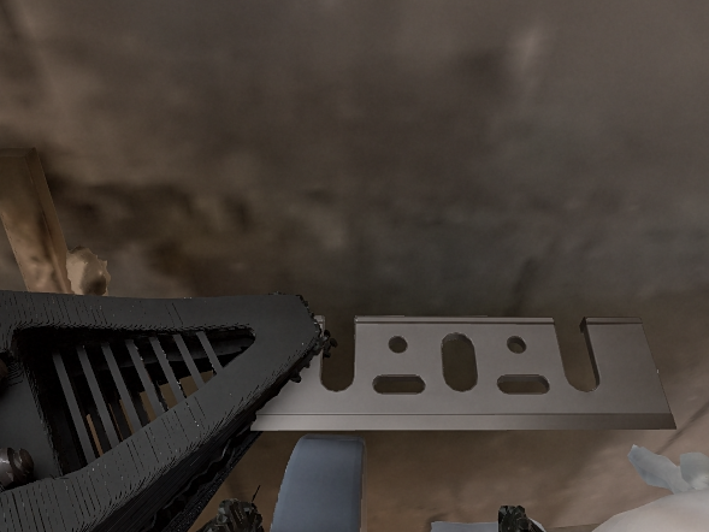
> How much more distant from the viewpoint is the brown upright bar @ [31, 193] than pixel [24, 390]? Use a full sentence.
Along the optical axis, the brown upright bar @ [31, 193] is offset behind pixel [24, 390] by 4.2 inches.
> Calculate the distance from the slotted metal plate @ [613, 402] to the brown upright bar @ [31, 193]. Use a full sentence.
The slotted metal plate @ [613, 402] and the brown upright bar @ [31, 193] sit about 8.3 inches from each other.
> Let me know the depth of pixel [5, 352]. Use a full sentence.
The distance from the camera to pixel [5, 352] is 4.7 inches.
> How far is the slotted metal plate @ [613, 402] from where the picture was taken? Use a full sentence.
From where the picture was taken, the slotted metal plate @ [613, 402] is about 5.2 inches away.
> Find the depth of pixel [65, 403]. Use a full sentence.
From the look of it, pixel [65, 403] is 5.7 inches from the camera.
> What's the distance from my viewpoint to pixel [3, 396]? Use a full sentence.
The distance from the camera to pixel [3, 396] is 4.8 inches.
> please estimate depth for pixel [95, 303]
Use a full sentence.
The depth of pixel [95, 303] is 5.3 inches.
